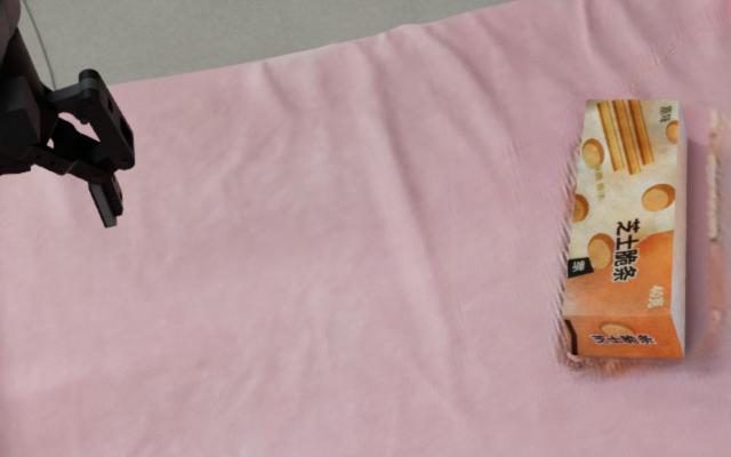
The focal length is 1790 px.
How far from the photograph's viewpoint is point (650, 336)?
1.313m

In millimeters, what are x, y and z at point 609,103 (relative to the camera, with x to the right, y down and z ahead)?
(198, -102, 1452)

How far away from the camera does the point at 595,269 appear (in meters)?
1.333

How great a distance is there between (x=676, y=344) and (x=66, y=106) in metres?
0.532

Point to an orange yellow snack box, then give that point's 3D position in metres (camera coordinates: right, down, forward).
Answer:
(617, 147), at (0.199, -0.064, 1.415)

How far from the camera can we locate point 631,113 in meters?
1.439

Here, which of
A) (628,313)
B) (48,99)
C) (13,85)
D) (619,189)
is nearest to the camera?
(13,85)

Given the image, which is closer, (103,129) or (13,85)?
(13,85)

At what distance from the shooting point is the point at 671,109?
143.4cm

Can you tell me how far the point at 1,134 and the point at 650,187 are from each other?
0.622m

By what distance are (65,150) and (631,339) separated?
494 mm

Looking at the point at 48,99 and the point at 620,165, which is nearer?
the point at 48,99

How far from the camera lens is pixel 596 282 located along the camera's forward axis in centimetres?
132.3

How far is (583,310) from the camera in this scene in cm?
130.8

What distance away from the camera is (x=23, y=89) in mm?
906

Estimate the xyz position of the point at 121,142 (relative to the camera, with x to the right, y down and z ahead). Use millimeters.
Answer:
(-138, -49, 1009)

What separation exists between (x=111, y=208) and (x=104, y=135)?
0.206 feet

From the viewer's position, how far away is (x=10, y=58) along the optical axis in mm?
948
